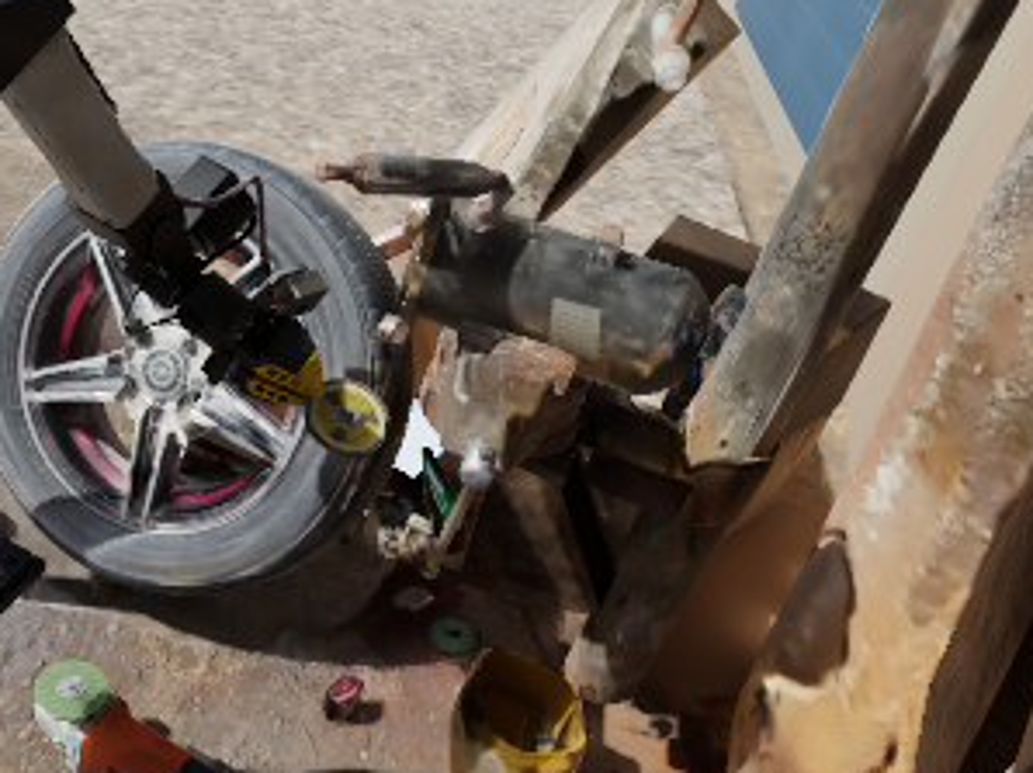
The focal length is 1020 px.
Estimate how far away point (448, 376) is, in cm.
85.1
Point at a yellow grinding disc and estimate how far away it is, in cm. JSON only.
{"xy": [337, 393], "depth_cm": 93.7}
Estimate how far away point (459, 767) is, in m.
1.068
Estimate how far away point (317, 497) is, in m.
1.113
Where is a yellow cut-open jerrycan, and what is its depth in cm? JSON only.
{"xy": [514, 698], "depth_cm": 115.5}
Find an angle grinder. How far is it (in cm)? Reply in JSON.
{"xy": [136, 757], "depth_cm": 104.9}
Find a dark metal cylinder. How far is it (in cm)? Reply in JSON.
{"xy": [629, 299], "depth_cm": 81.1}
